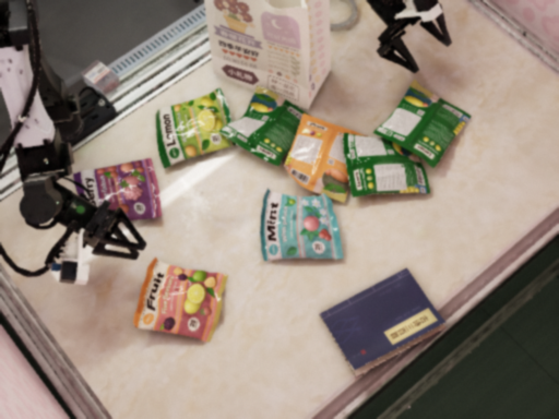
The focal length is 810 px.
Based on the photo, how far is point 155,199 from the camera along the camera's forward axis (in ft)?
5.085

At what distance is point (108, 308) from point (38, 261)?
0.170 meters

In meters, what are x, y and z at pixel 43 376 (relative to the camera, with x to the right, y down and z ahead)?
(-0.642, 0.455, 2.194)

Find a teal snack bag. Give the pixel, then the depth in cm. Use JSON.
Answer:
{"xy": [305, 232], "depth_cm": 148.1}

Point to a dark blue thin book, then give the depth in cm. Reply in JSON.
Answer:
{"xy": [356, 335], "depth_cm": 141.7}

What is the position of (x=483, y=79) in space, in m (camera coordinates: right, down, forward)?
(0.420, -0.269, 1.666)

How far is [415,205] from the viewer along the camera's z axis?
1.541 meters

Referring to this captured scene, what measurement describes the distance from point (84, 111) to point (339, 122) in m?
0.513

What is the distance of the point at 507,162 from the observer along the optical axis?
157.6cm

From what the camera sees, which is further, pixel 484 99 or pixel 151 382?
pixel 484 99

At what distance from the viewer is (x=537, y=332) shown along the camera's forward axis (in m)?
2.204

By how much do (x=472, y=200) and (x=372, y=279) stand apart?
0.254 metres

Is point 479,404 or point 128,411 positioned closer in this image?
point 128,411

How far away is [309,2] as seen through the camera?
1483 millimetres

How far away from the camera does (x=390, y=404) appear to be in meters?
2.130

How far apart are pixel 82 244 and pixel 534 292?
4.063 feet

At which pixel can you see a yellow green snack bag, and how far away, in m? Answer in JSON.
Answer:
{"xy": [178, 139], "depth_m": 1.585}

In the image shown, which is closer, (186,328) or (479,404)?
(186,328)

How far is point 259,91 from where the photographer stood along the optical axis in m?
1.641

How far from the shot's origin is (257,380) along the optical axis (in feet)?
4.594
